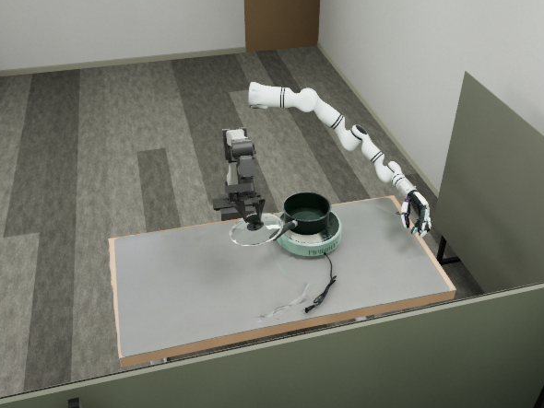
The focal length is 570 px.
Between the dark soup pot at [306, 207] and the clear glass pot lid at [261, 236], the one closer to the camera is the clear glass pot lid.
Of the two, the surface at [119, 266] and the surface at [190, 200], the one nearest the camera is the surface at [119, 266].
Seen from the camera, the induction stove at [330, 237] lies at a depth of 2.22 metres.
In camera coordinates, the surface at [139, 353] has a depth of 1.90 metres.
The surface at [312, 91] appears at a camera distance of 2.36 metres.
